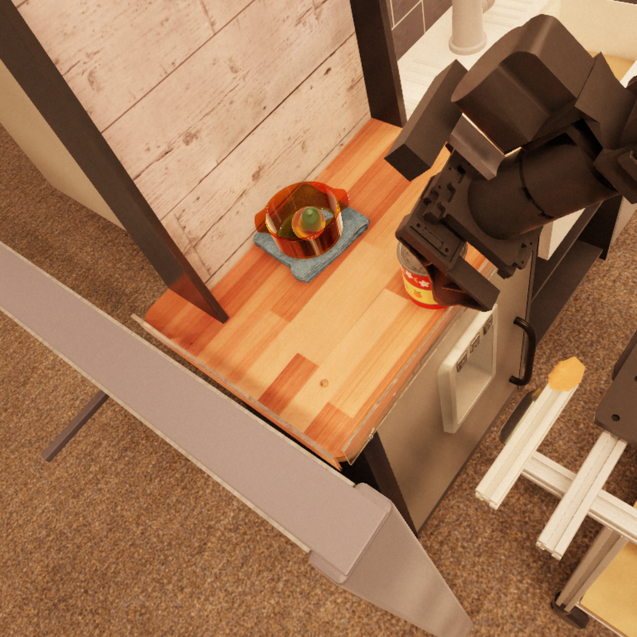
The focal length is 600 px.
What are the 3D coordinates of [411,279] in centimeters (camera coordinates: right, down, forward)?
(8.7, -3.7, 55.9)

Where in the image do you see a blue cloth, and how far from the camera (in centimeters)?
(308, 272), 63.8 centimeters

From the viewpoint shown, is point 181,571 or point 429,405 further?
point 181,571

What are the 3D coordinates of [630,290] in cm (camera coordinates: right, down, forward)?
(59.1, -5.3, 113.6)

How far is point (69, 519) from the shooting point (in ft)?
3.739

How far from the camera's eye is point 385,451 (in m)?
0.656

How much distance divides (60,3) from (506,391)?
0.843 m

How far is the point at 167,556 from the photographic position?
1058 millimetres

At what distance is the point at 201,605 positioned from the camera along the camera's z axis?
1000 millimetres

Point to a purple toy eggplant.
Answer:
(306,217)

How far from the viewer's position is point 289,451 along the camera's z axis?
273 mm

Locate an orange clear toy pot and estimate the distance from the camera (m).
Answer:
(276, 213), 0.667 m

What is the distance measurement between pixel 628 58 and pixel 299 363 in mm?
663

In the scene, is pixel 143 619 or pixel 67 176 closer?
pixel 143 619

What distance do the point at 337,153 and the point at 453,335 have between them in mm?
266

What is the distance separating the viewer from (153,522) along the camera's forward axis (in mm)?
1098

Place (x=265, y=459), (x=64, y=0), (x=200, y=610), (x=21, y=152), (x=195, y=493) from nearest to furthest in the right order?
1. (x=265, y=459)
2. (x=64, y=0)
3. (x=200, y=610)
4. (x=195, y=493)
5. (x=21, y=152)

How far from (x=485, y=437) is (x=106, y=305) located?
0.908 metres

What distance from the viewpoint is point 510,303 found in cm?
78.3

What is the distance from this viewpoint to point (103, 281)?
146.5 cm
